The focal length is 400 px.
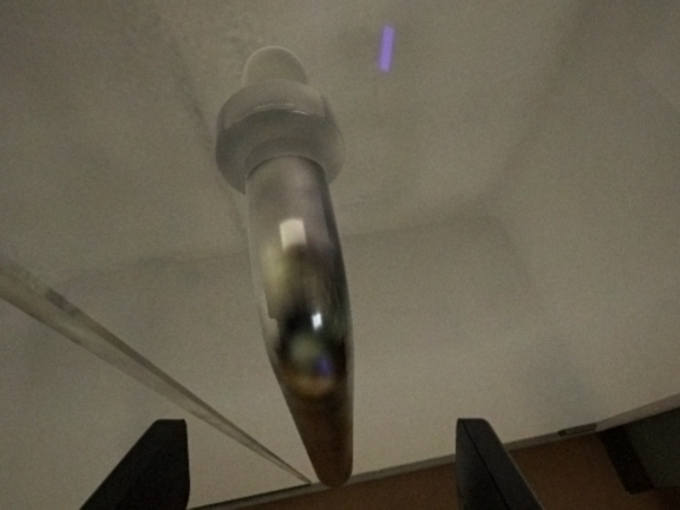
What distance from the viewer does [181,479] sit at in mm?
91

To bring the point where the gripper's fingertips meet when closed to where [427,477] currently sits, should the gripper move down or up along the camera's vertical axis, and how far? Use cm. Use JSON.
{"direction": "down", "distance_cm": 54.1}

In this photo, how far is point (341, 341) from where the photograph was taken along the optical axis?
0.286ft

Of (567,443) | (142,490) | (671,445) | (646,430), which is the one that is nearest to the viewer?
(142,490)

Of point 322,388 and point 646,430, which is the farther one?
point 646,430

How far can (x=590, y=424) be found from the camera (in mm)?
1063

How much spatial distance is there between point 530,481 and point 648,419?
328 mm

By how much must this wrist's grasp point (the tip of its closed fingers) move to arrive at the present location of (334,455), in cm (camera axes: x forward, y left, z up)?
(5.1, -0.2, -2.8)

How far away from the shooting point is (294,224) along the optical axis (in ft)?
0.28

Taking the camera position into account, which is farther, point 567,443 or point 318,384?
point 567,443

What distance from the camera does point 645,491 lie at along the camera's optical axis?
3.378 feet

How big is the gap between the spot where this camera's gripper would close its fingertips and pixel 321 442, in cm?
3.5

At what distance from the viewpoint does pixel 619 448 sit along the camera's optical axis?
104.2 cm

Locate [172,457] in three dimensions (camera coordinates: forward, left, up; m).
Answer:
(0.087, 0.036, -0.043)

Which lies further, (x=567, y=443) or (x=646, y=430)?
(x=567, y=443)

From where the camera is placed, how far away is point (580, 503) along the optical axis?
1.02 meters

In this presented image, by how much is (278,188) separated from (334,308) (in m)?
0.03

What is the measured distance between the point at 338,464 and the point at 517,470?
112mm

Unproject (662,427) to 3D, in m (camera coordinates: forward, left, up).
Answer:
(0.895, -0.730, -0.392)

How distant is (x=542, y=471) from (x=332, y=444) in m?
1.19

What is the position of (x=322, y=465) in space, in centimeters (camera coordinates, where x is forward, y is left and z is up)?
(16.7, 0.7, -8.8)

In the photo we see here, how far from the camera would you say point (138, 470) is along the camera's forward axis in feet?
0.24

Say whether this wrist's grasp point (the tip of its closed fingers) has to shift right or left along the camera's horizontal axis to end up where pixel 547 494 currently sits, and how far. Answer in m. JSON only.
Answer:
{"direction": "right", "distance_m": 0.540}

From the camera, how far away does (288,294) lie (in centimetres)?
8.1

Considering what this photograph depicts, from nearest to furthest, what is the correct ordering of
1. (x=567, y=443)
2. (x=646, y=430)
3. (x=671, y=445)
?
(x=671, y=445)
(x=646, y=430)
(x=567, y=443)

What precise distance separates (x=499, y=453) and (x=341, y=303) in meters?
0.04

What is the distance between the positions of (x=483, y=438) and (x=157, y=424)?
0.07 metres
